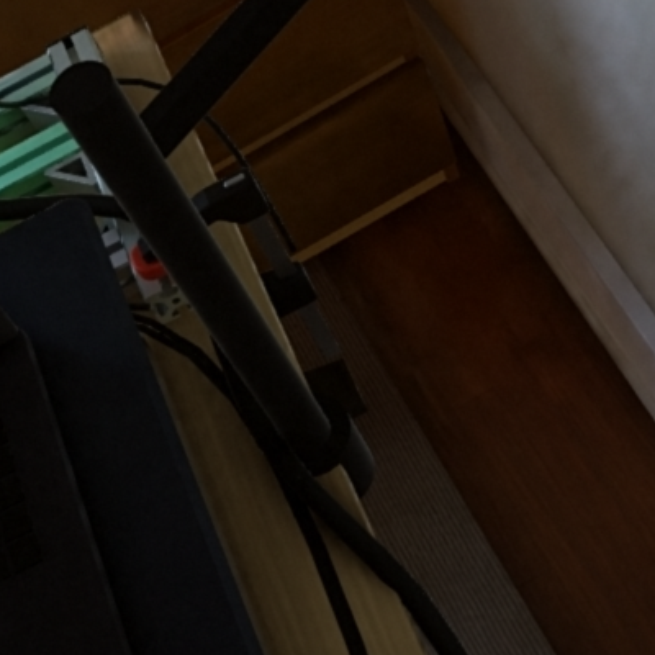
- In this picture, how far from the camera is the spot at column 596, row 311?
- roughly 1.79 m
- What depth does the camera see the spot at column 411, row 654 at?
- roughly 0.91 m
- Is the spot at column 457, row 601 further back in the scene than the spot at column 271, row 365? (yes/no)
- yes
- Measure the straight-line distance from the spot at column 411, row 654 to the spot at column 271, row 365.
- roughly 0.20 m
- Depth to the spot at column 641, row 135, please.
- roughly 1.28 m
- What distance is the spot at column 570, row 64 from the camera at?
- roughly 1.39 m
